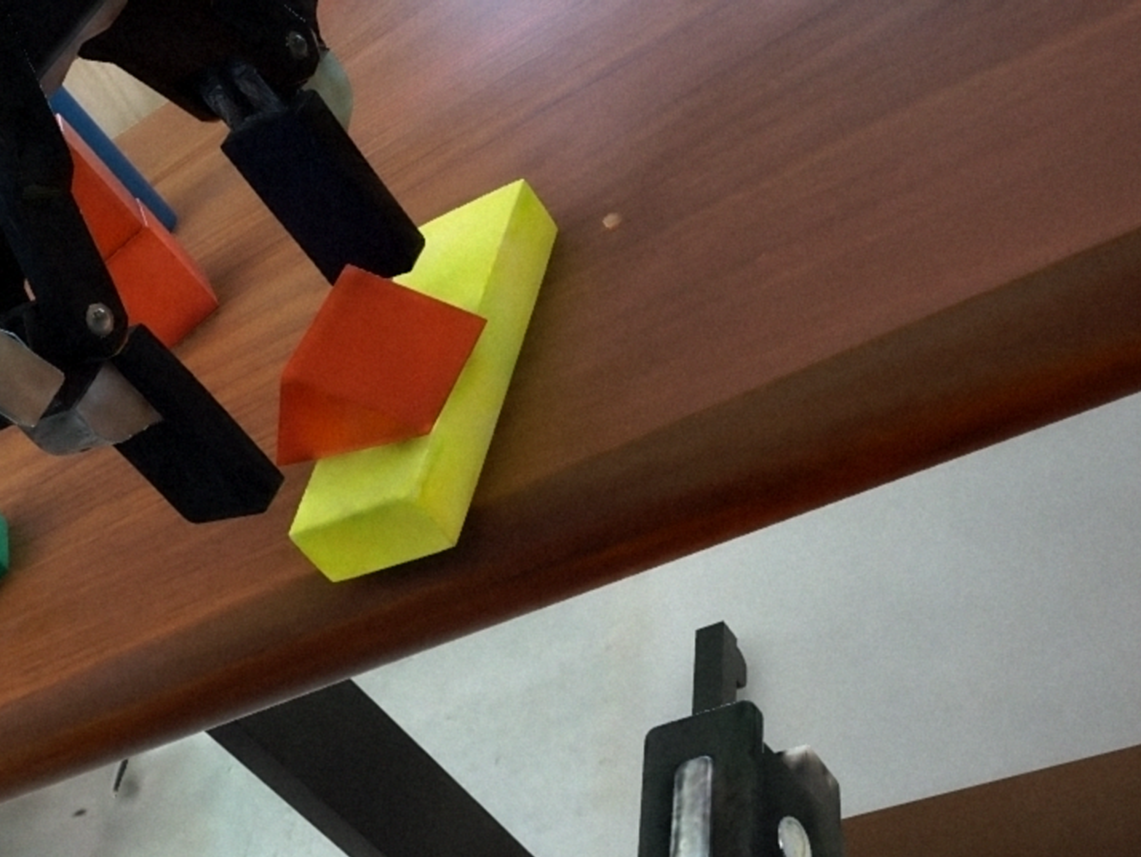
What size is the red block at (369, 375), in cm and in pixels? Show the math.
Physical size ≈ 3.4 cm
Opposite edges: (329, 457), (413, 289)
Size in the image = √((413 - 329)² + (457 - 289)²) = 188 px
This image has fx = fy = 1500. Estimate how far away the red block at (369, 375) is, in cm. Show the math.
Depth = focal length × physical size / size in the image = 1500 × 3.4 / 188 = 27.1 cm
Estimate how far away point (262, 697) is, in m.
0.302
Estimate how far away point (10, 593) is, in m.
0.370
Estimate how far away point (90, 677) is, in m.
0.317
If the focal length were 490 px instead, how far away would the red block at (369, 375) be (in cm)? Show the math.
Depth = focal length × physical size / size in the image = 490 × 3.4 / 188 = 8.9 cm
